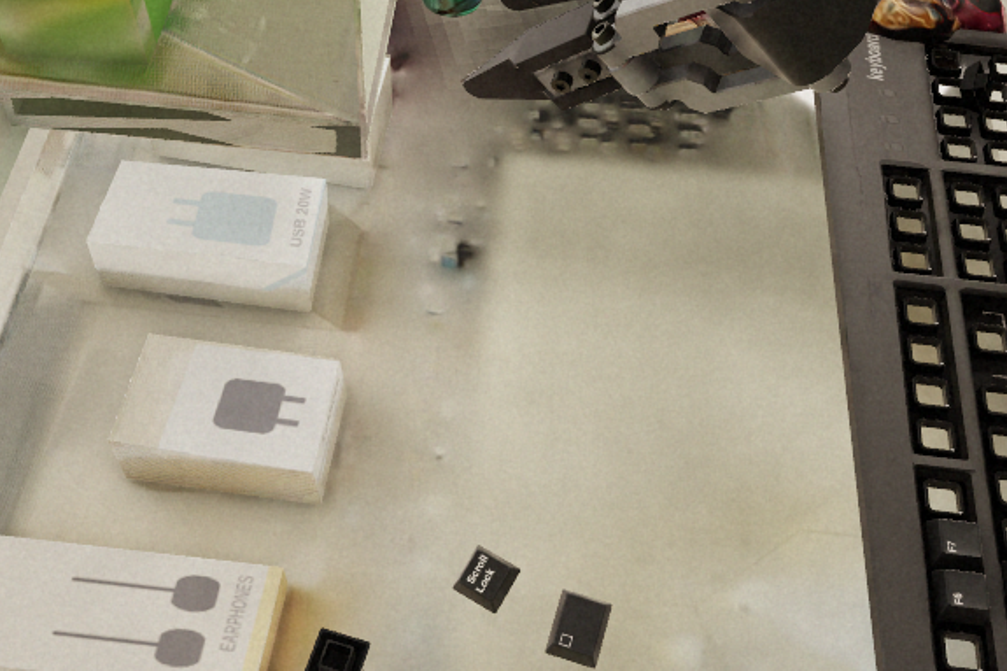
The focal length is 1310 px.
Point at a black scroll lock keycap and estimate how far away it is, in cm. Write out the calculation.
Position in the image: (491, 582)
Edges: (465, 566), (508, 592)
Apparent size = sqrt((508 - 465)^2 + (592 - 566)^2) = 50 px
Real size ≈ 1.7 cm
Depth = focal length * real size / apparent size = 1310 * 1.7 / 50 = 44.5 cm
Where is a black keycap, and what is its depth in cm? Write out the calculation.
Position in the image: (570, 622)
Edges: (570, 660), (588, 596)
Apparent size = sqrt((588 - 570)^2 + (660 - 596)^2) = 66 px
Real size ≈ 2.2 cm
Depth = focal length * real size / apparent size = 1310 * 2.2 / 66 = 43.7 cm
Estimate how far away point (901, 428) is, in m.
0.484
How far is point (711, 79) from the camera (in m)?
0.312
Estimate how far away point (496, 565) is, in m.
0.454
